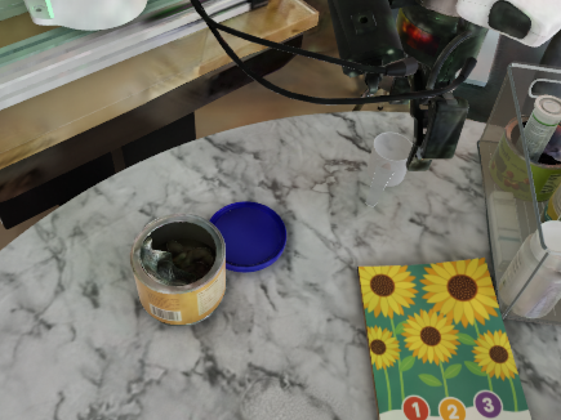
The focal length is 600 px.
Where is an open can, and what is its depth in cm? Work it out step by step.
Location: (183, 263)
Edges: (176, 213), (180, 325)
Size in the image = √((180 - 176)² + (325 - 213)²) = 112 px
Real size ≈ 10.4 cm
Distance from the camera = focal length · real size / size in the image = 600 · 10.4 / 112 = 55.7 cm
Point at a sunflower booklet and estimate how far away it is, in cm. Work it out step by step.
Location: (457, 348)
Edges: (371, 375), (513, 356)
Size in the image = √((513 - 371)² + (375 - 356)²) = 143 px
Real size ≈ 13.1 cm
Distance from the camera = focal length · real size / size in the image = 600 · 13.1 / 143 = 55.0 cm
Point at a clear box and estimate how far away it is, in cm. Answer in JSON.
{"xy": [534, 277], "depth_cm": 53.0}
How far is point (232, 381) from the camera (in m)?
0.530
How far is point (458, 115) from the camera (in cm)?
48.2
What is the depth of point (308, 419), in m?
0.513
